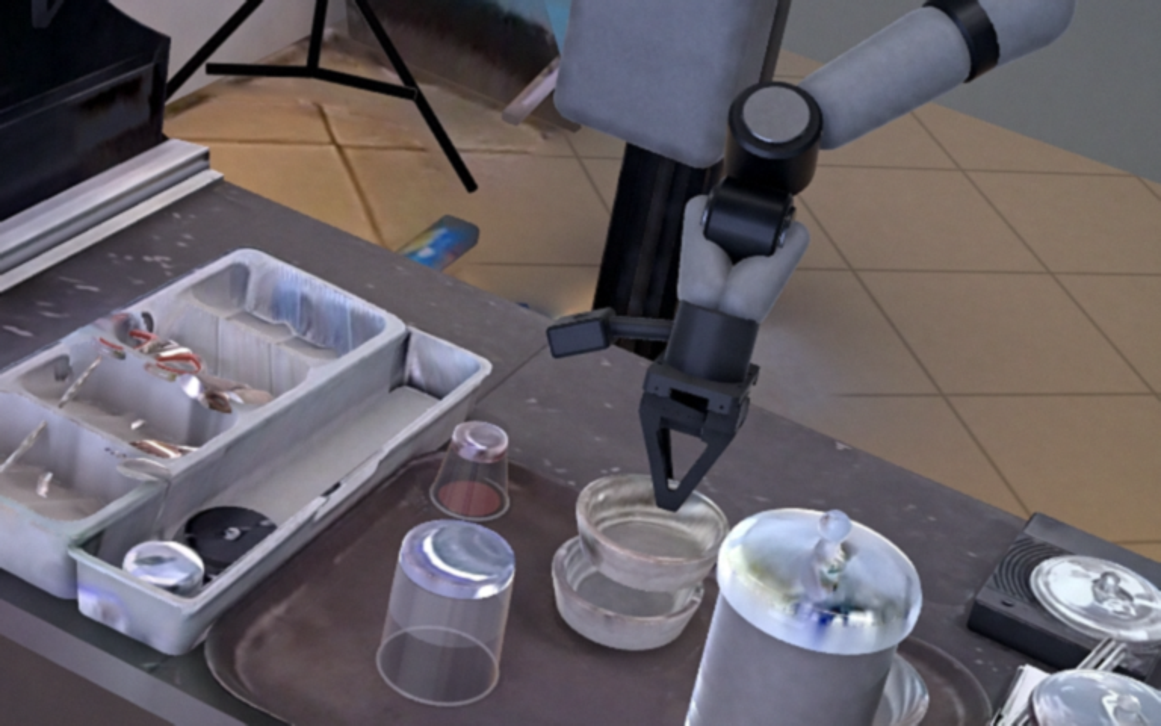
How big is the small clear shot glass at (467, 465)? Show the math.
Real span ≈ 7.0 cm
Opposite edges: (467, 422), (469, 520)
Span in the image = sqrt((469 - 467)^2 + (520 - 422)^2) = 98 px
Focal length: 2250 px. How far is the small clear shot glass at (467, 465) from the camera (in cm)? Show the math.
Distance = focal length * real span / span in the image = 2250 * 7.0 / 98 = 160.7 cm
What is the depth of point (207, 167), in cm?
199.9
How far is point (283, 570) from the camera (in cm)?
150.0
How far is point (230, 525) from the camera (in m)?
1.540
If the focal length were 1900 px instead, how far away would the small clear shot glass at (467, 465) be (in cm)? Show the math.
Distance = focal length * real span / span in the image = 1900 * 7.0 / 98 = 135.7 cm
